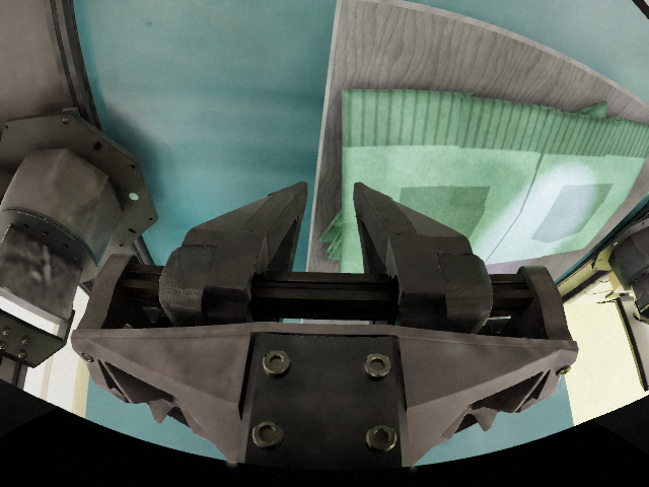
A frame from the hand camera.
Which is closer to where the photo was taken from, point (x=201, y=74) or point (x=605, y=127)?
Options: point (x=605, y=127) | point (x=201, y=74)
point (x=605, y=127)
Which is closer to where the photo was taken from, point (x=205, y=69) or point (x=353, y=362)?
Options: point (x=205, y=69) | point (x=353, y=362)
point (x=353, y=362)
Which is closer to where the photo was taken from, point (x=174, y=21) or point (x=186, y=113)?
Options: point (x=174, y=21) | point (x=186, y=113)
point (x=174, y=21)
